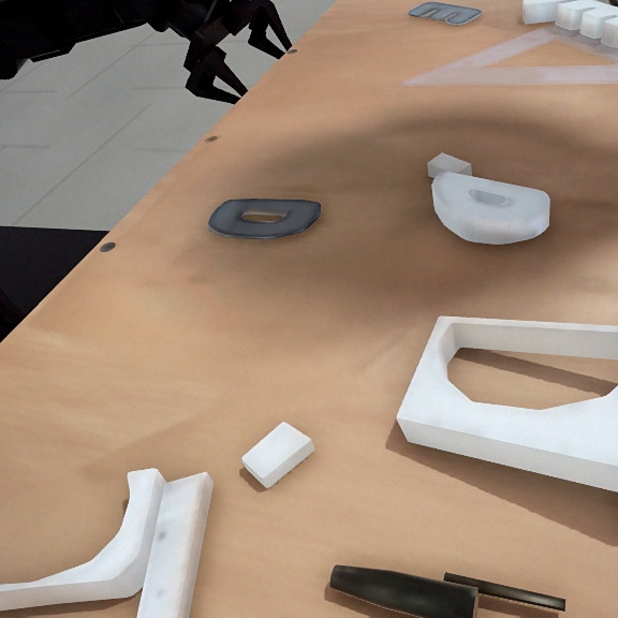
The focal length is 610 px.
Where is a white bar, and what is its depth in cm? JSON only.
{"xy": [173, 518], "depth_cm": 21.3}
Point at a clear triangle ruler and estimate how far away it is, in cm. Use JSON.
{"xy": [461, 71], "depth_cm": 44.1}
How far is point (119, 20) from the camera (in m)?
0.801
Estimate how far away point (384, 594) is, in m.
0.182
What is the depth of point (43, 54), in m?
0.850
